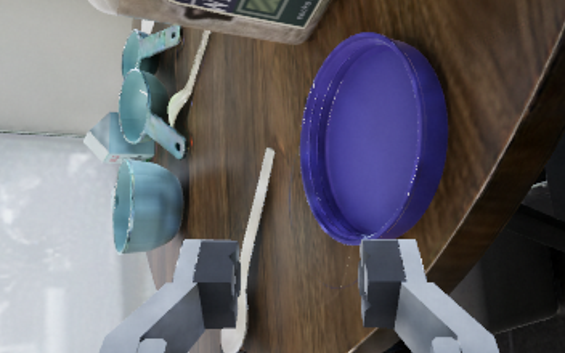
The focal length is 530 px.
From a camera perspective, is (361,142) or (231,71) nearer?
(361,142)

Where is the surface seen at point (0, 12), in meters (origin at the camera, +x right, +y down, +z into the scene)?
(-0.931, -0.545, 1.777)

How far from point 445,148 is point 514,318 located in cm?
111.6

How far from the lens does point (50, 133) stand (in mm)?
1762

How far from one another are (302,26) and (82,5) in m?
1.839

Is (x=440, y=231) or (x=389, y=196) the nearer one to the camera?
(x=440, y=231)

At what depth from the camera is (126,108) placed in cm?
61.8

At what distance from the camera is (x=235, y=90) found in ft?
1.364

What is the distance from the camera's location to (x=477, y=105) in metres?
0.194

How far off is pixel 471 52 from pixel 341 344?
15.6 centimetres

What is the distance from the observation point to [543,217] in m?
0.547

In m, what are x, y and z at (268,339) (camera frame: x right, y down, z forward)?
(-0.009, 0.104, 0.344)

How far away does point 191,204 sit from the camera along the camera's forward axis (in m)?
0.503

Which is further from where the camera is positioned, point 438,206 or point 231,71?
point 231,71

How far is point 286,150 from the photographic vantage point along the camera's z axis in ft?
1.090

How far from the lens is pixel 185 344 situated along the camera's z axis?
5.30 inches

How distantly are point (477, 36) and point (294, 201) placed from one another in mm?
157
